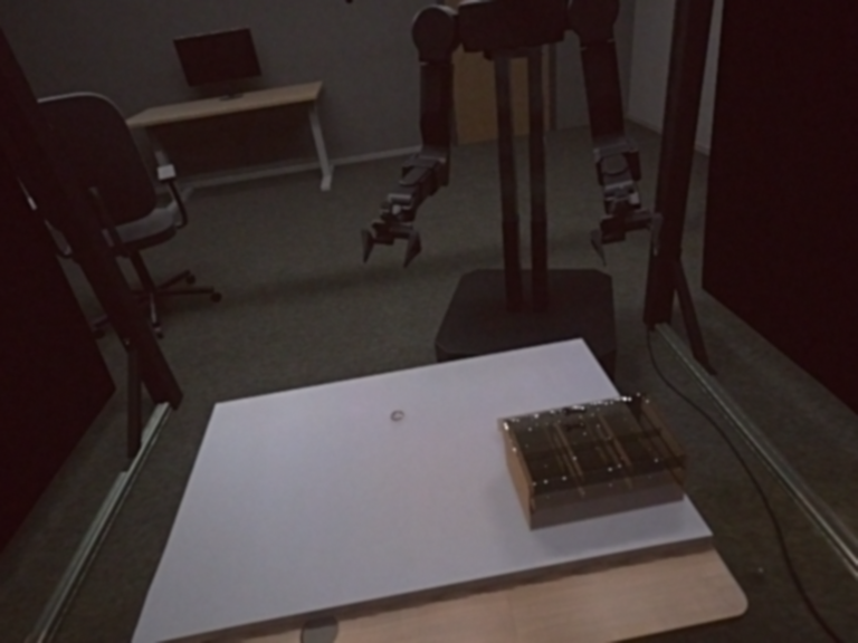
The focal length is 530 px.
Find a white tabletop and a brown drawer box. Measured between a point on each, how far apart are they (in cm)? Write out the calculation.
White tabletop: pixel (322, 492), depth ≈ 88.4 cm
Brown drawer box: pixel (634, 433), depth ≈ 77.0 cm
Gap across the image ≈ 49.4 cm
Depth gap = 88.4 - 77.0 = 11.4 cm
Distance = sqrt(gap across the image^2 + depth gap^2) = sqrt(49.4^2 + 11.4^2) = 50.7 cm
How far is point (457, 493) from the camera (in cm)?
84.5
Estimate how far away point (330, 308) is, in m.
2.638
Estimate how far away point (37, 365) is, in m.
1.684
